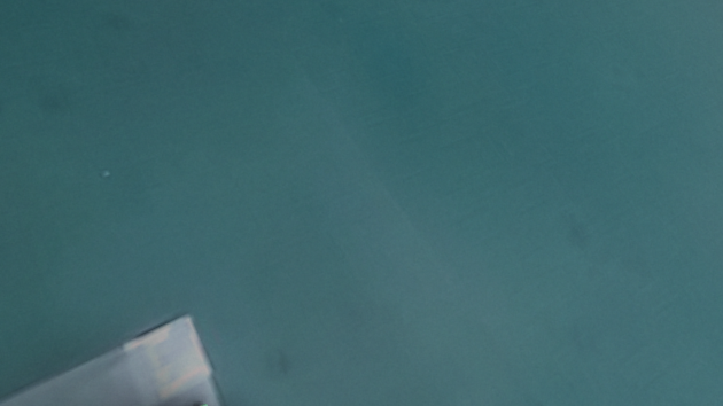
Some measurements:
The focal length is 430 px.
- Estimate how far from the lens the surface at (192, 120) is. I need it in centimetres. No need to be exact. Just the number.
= 15
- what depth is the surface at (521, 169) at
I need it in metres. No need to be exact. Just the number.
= 0.21
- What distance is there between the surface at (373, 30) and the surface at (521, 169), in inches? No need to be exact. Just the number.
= 4
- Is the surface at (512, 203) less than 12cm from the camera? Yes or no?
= no
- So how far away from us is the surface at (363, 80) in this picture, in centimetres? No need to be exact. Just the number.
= 19
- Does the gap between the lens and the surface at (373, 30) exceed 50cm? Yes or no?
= no
